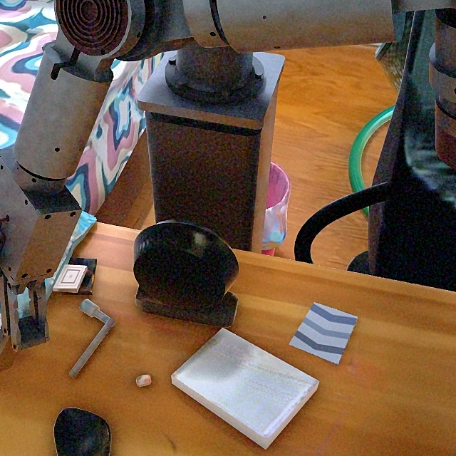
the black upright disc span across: 0.105 m
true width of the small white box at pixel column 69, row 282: 0.029 m
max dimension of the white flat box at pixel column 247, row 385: 0.117 m
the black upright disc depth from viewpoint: 0.553 m
